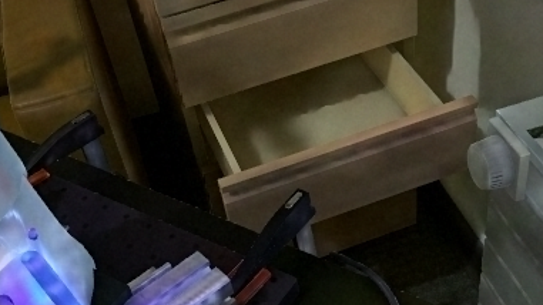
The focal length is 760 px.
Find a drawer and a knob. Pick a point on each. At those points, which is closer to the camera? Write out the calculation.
Drawer: pixel (234, 27), depth ≈ 108.6 cm
Knob: pixel (492, 170), depth ≈ 89.3 cm
Comparison: 89.3 < 108.6
Answer: knob
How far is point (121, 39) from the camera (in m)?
1.66
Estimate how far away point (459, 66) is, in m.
1.30
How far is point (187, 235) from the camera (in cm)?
62.9
